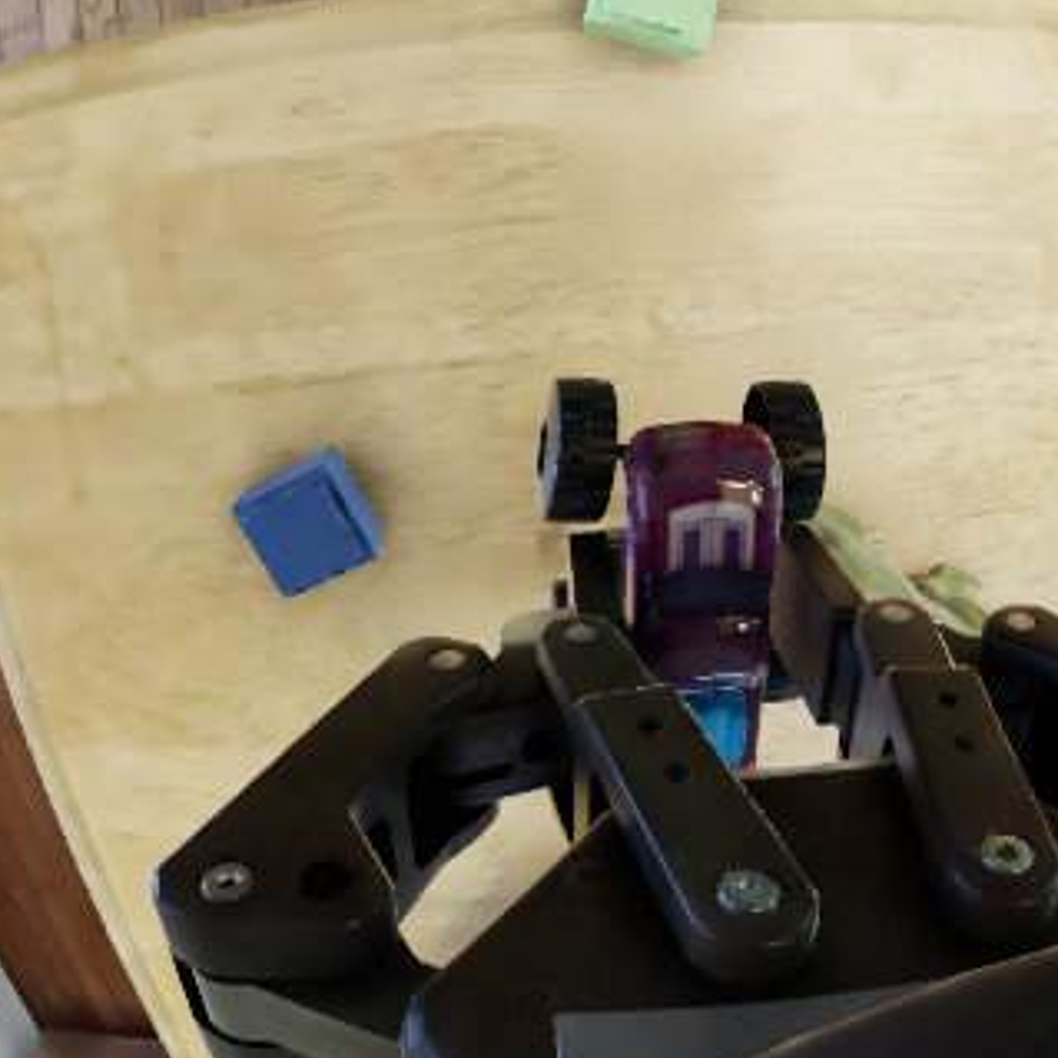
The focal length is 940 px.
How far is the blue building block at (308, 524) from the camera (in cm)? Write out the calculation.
Real size ≈ 3.6 cm
Edge pixels: (256, 551), (364, 496)
Apparent size = √((364 - 256)² + (551 - 496)²) = 121 px
Distance from the camera = focal length · real size / apparent size = 940 · 3.6 / 121 = 28.0 cm
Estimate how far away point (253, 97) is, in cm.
24.3
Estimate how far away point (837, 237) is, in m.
0.26
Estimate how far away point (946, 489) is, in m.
0.28
